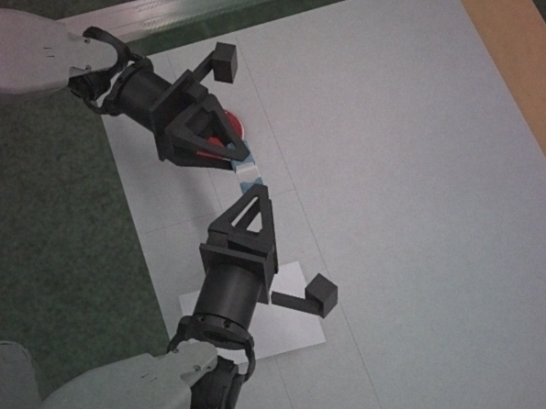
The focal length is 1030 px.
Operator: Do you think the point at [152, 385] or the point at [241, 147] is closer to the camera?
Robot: point at [152, 385]
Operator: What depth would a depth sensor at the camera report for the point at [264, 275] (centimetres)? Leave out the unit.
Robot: 100.8
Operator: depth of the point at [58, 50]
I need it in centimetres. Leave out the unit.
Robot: 110.0
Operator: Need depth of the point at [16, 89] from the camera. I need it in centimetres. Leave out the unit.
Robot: 107.7
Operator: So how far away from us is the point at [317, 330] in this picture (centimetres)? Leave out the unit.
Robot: 115.3
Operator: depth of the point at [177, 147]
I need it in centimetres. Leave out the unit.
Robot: 111.7
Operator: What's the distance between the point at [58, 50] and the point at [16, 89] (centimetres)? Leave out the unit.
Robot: 6.3
